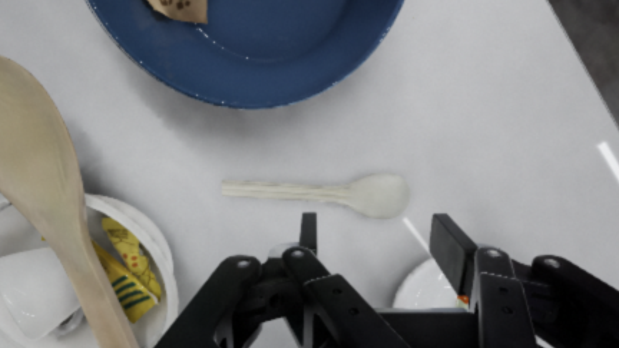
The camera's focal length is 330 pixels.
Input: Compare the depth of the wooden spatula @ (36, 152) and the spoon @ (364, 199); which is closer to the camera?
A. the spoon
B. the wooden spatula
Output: B
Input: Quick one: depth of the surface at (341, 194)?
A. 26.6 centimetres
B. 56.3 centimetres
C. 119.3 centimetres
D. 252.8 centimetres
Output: A
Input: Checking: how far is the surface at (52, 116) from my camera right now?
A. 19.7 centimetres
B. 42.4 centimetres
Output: A
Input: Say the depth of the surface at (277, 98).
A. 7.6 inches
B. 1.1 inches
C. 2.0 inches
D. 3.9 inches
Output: A
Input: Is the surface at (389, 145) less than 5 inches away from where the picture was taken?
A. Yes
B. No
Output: B
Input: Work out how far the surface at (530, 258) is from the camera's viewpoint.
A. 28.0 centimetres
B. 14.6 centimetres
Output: A
